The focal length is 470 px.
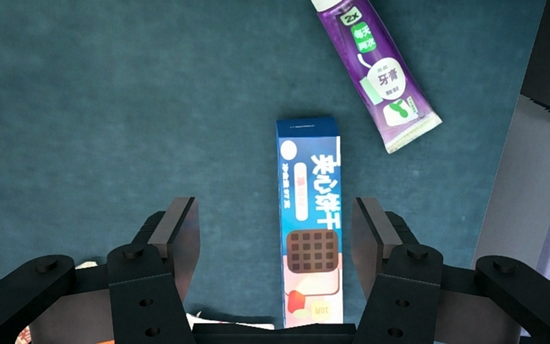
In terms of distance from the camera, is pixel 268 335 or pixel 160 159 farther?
pixel 160 159

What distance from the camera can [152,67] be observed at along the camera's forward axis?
1.260 ft

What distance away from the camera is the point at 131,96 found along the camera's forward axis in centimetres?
39.2

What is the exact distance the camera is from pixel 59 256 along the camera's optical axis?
11.2 centimetres

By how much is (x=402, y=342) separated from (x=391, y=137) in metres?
0.342

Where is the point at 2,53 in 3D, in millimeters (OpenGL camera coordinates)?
(-217, 94, -376)

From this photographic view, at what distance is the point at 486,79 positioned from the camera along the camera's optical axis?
398 millimetres

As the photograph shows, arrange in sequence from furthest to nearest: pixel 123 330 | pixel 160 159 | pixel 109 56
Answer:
pixel 160 159
pixel 109 56
pixel 123 330

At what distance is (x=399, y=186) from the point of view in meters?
0.432

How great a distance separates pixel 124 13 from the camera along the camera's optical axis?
0.368 metres

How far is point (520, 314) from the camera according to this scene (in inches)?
3.70

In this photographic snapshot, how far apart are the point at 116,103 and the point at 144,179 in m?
0.071

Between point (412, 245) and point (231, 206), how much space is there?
32.8cm

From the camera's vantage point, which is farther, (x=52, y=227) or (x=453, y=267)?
(x=52, y=227)

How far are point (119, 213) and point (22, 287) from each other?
346mm

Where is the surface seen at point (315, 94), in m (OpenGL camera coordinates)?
(0.034, 0.065, -0.397)

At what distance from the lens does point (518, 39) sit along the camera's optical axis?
0.386m
